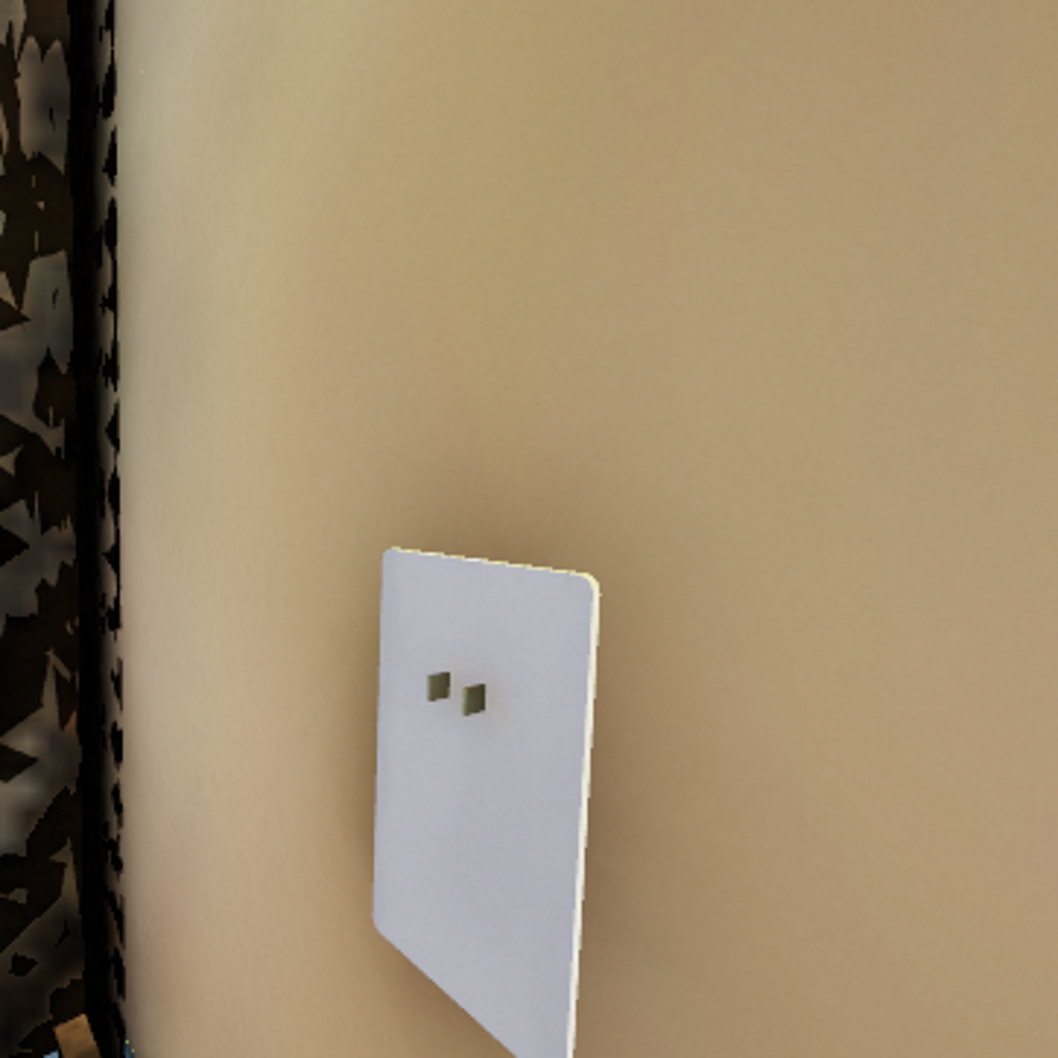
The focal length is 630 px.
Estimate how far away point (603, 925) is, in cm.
12.6
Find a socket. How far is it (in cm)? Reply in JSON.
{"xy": [463, 811], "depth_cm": 15.2}
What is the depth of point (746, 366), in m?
0.101
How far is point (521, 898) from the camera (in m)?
0.139
